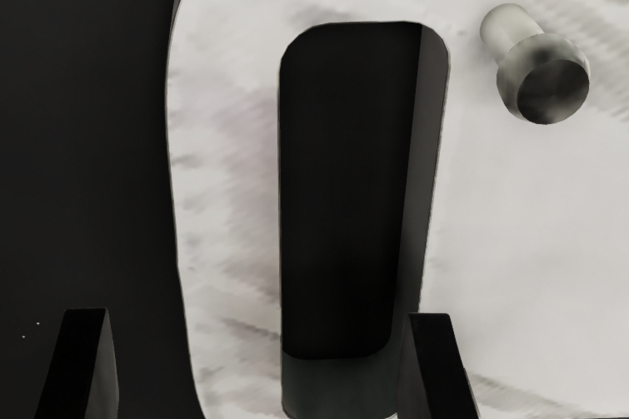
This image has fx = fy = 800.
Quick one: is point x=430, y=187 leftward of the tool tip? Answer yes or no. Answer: no
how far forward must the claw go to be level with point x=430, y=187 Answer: Looks like 0.021 m.
